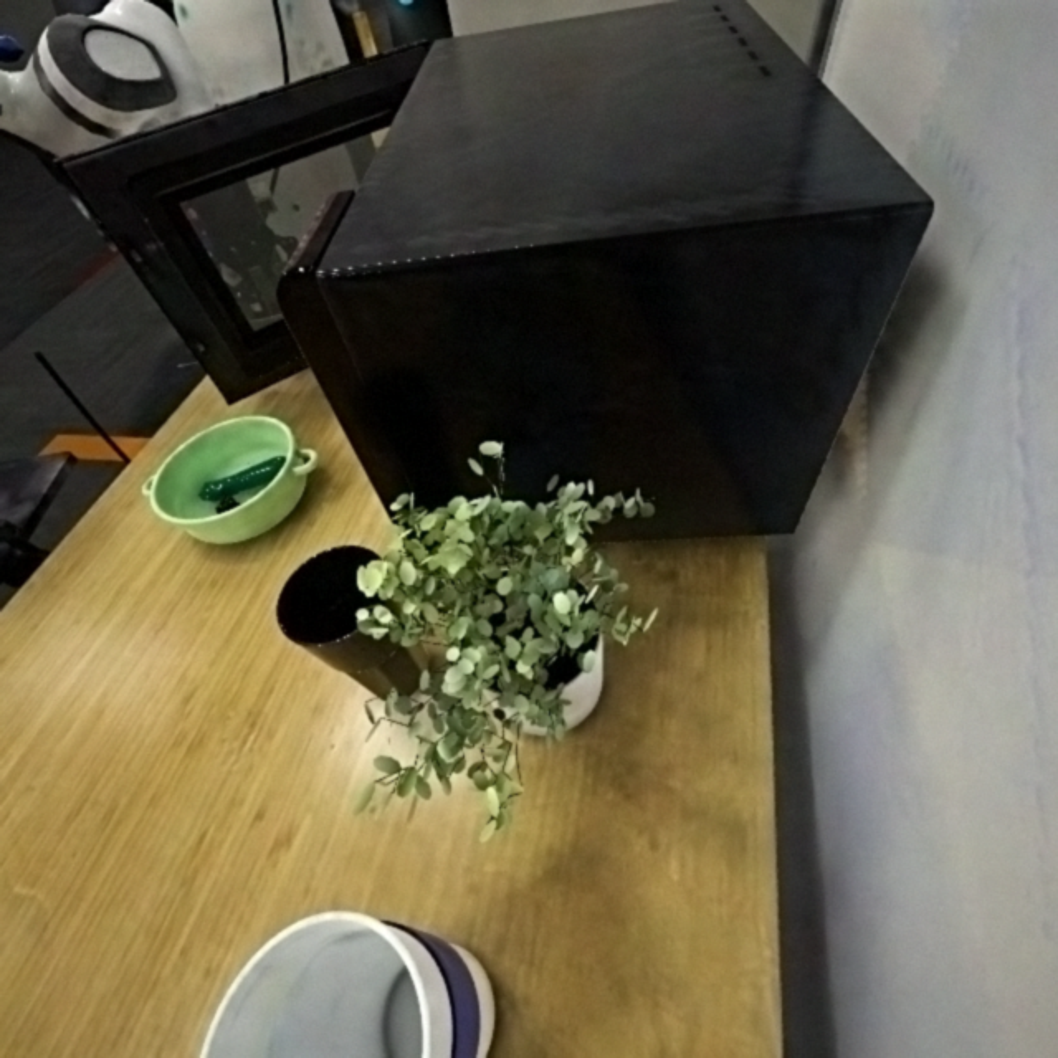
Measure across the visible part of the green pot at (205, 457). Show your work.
True span ~ 14.8 cm
Opposite edges: (185, 528), (287, 426)
Span in pixels = sqrt((287 - 185)**2 + (528 - 426)**2) = 144 px
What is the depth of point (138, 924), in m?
0.380
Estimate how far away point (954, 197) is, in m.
0.307
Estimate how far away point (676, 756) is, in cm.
39.2
